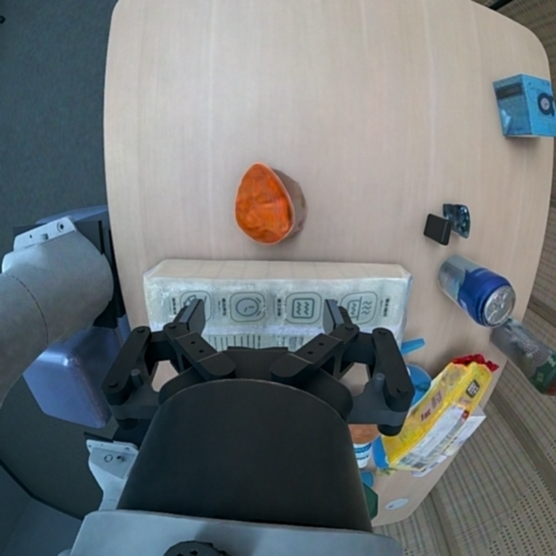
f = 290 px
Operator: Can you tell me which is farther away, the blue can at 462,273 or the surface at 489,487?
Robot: surface at 489,487
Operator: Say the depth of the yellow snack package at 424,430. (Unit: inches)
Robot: 13.2
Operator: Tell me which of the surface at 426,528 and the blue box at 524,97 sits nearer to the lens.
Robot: blue box at 524,97
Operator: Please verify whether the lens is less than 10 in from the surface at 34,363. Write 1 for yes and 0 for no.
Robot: 0
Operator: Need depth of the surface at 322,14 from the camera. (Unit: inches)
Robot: 9.9
